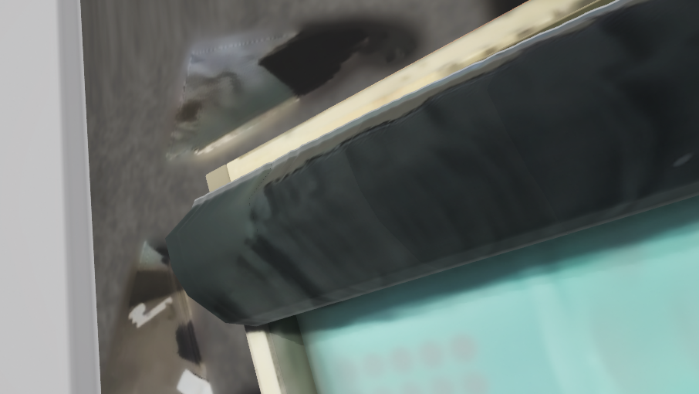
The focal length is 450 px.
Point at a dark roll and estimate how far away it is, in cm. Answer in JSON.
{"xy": [239, 280], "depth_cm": 33.0}
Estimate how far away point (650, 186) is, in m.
0.23
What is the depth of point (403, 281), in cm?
32.8
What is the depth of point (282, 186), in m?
0.31
